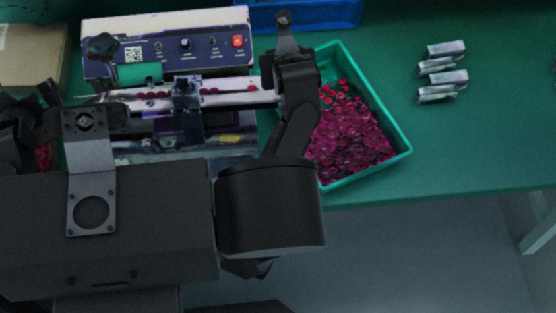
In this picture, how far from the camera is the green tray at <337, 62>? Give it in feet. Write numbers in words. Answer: Five feet.
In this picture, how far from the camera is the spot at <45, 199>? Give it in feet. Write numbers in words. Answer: Two feet.
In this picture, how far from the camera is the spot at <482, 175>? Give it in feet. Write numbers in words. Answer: Five feet.
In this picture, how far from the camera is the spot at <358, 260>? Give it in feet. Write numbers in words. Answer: Seven feet.
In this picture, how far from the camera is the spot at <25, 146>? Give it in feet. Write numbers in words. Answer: Three feet.
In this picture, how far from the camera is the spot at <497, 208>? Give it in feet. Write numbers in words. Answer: Seven feet.
